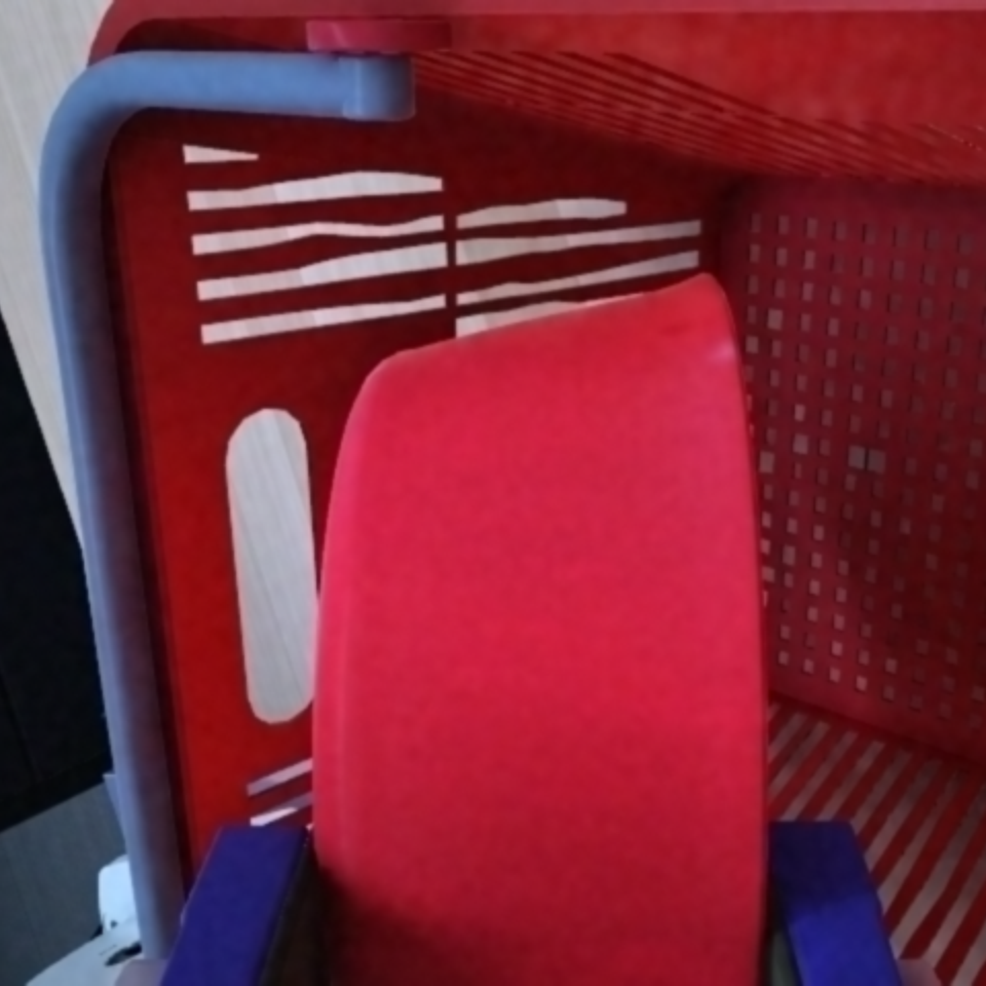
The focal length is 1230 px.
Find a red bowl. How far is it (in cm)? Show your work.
Location: (567, 607)
Edge pixels: (316, 629), (765, 629)
Size in pixels = 765 - 316 = 449 px
Actual size: about 4.8 cm
Distance = focal length * actual size / size in pixels = 1230 * 4.8 / 449 = 13.1 cm
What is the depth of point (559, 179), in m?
0.245
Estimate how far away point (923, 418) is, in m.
0.264
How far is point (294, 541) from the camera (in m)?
0.417
